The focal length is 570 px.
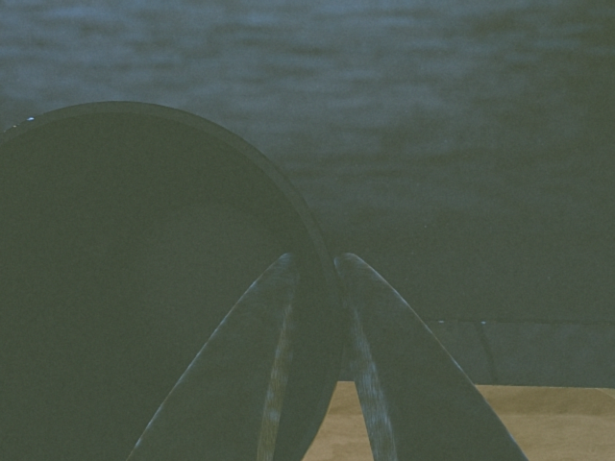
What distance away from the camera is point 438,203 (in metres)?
0.225

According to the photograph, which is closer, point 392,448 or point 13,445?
point 392,448

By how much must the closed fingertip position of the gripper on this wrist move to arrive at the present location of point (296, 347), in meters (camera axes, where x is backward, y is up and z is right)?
(-0.046, -0.026, -0.006)

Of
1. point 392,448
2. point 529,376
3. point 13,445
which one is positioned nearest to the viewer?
point 392,448

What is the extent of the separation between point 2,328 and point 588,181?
8.17 inches

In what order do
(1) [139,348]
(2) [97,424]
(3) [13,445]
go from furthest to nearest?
(1) [139,348]
(2) [97,424]
(3) [13,445]

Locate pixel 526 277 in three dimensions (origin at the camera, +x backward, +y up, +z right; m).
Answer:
(-0.224, -0.018, 0.086)

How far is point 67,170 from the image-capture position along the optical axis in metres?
0.135

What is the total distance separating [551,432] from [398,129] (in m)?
0.364

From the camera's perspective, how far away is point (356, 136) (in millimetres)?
226

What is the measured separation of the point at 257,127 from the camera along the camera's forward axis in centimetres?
22.7

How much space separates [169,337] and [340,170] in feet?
0.297

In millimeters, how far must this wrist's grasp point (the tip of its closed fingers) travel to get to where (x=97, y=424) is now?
75

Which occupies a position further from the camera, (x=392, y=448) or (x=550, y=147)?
(x=550, y=147)

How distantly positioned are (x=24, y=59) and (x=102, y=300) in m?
0.110

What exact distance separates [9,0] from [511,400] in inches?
17.56

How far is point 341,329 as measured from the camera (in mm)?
105

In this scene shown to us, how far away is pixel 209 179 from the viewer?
0.572 ft

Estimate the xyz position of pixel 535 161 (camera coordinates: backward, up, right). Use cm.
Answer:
(-22.4, 2.7, 9.0)

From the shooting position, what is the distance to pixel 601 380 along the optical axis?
22.3 centimetres

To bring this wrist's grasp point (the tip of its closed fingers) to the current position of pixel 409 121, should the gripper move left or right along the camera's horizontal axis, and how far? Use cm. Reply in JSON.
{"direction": "right", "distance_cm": 3.8}

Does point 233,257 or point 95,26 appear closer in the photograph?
point 233,257

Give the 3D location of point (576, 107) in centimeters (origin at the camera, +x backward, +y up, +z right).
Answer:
(-22.4, 4.9, 10.6)

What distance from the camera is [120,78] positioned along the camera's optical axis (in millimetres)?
228

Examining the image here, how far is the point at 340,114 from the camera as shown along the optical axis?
0.226 meters

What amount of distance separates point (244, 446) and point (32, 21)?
0.217 m

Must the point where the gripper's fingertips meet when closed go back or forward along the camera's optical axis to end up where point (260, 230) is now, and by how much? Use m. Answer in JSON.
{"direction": "forward", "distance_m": 0.068}
